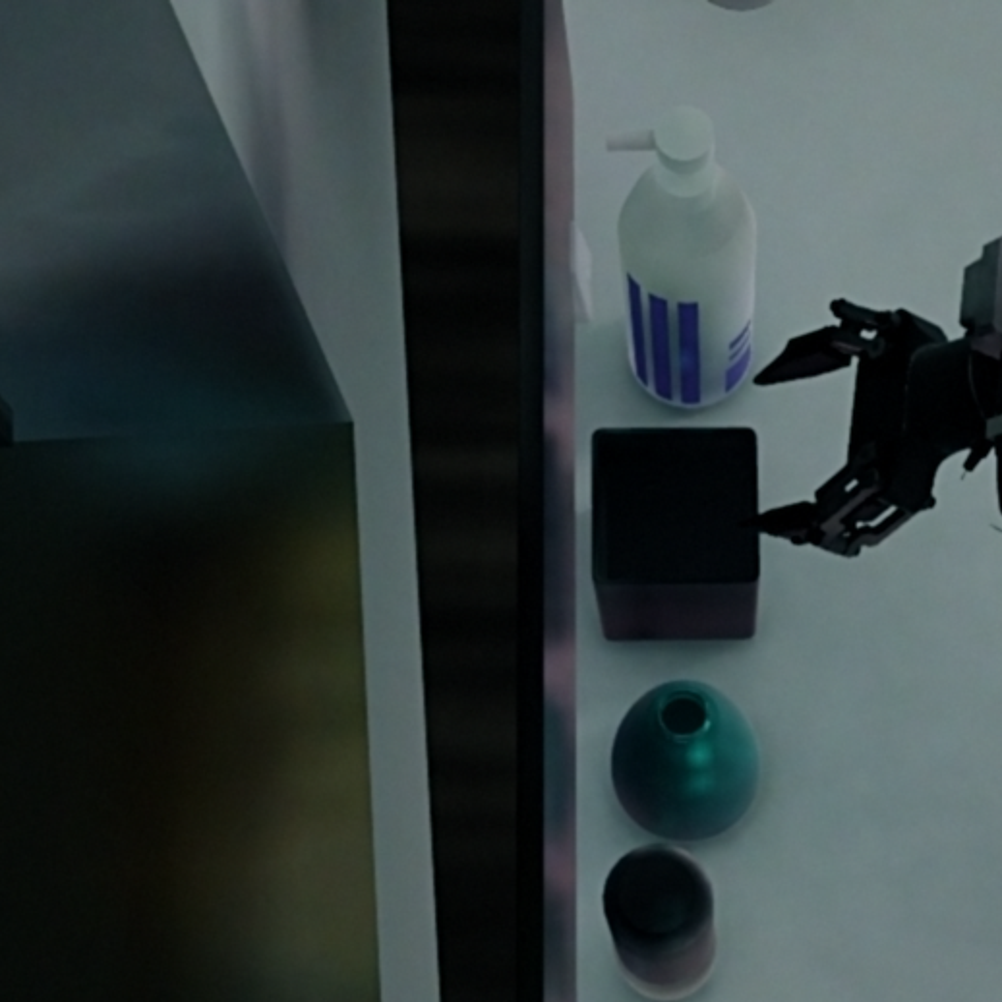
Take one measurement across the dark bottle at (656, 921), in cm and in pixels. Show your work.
True span: about 4.8 cm
Opposite edges: (609, 926), (713, 917)
Span in the image = sqrt((713 - 609)^2 + (926 - 917)^2) = 104 px
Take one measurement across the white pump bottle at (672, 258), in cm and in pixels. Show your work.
True span: about 6.9 cm
Opposite edges: (621, 264), (755, 249)
Span in the image = sqrt((755 - 621)^2 + (264 - 249)^2) = 135 px
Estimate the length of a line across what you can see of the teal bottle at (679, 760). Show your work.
True span: about 7.9 cm
Opposite edges: (611, 760), (759, 760)
Span in the image = 759 - 611 = 148 px
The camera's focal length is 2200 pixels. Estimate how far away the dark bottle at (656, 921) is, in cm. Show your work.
Depth = focal length * true span / span in the image = 2200 * 4.8 / 104 = 101.5 cm
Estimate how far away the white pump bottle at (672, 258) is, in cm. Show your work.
Depth = focal length * true span / span in the image = 2200 * 6.9 / 135 = 112.4 cm
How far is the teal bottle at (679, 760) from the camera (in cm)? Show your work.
Depth = focal length * true span / span in the image = 2200 * 7.9 / 148 = 117.4 cm
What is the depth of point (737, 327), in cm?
119.1
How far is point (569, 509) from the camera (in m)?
1.188
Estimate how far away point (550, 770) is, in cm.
100.8
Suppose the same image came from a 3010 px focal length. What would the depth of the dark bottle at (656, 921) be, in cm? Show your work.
Depth = focal length * true span / span in the image = 3010 * 4.8 / 104 = 138.9 cm
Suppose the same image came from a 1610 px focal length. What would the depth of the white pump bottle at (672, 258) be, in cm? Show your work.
Depth = focal length * true span / span in the image = 1610 * 6.9 / 135 = 82.3 cm
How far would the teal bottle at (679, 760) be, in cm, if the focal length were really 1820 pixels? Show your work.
Depth = focal length * true span / span in the image = 1820 * 7.9 / 148 = 97.1 cm
